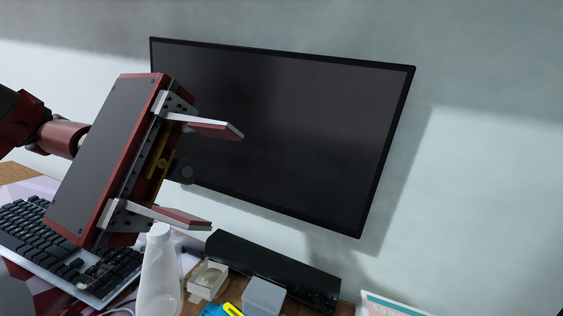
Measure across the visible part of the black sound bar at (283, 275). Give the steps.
Real size ≈ 29.6 cm
Edges: (205, 244), (338, 298)
Apparent size = √((338 − 205)² + (298 − 244)²) = 144 px
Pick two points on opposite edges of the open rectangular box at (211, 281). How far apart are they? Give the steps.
Real size ≈ 5.6 cm
Edges: (197, 270), (219, 287)
Apparent size = √((219 − 197)² + (287 − 270)²) = 28 px
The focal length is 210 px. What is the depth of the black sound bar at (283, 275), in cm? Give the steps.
Depth = focal length × real size / apparent size = 210 × 29.6 / 144 = 43.2 cm
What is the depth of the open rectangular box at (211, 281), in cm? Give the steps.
Depth = focal length × real size / apparent size = 210 × 5.6 / 28 = 42.0 cm
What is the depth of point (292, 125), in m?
0.377
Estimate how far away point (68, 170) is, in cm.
20.4
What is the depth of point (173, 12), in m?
0.453
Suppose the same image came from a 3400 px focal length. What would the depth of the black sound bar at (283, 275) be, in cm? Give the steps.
Depth = focal length × real size / apparent size = 3400 × 29.6 / 144 = 698.9 cm
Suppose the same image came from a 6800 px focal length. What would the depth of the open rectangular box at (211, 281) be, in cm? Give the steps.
Depth = focal length × real size / apparent size = 6800 × 5.6 / 28 = 1360.0 cm
